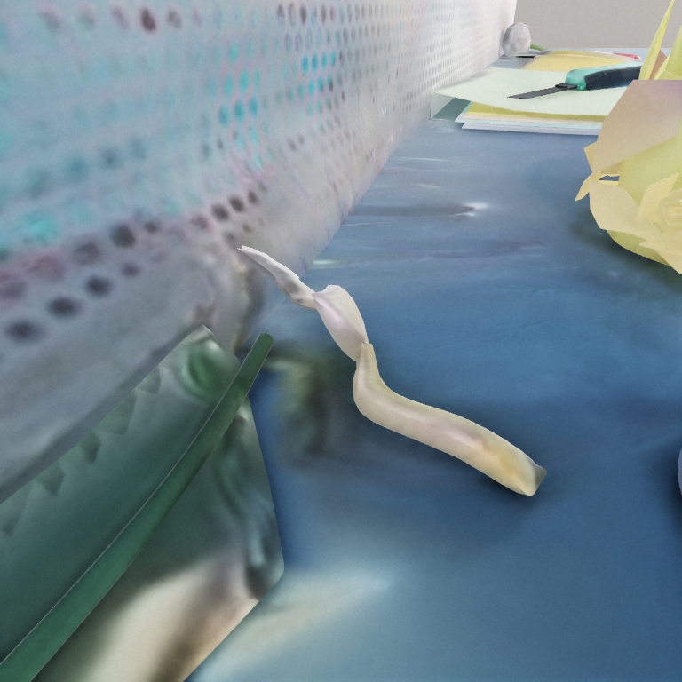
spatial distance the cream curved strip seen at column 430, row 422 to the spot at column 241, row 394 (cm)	4.7
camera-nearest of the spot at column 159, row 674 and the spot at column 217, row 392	spot at column 159, row 674
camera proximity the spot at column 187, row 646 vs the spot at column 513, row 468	spot at column 187, row 646
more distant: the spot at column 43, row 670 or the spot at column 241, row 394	spot at column 241, row 394
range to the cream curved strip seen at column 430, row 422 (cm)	10.1
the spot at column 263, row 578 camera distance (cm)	9.0
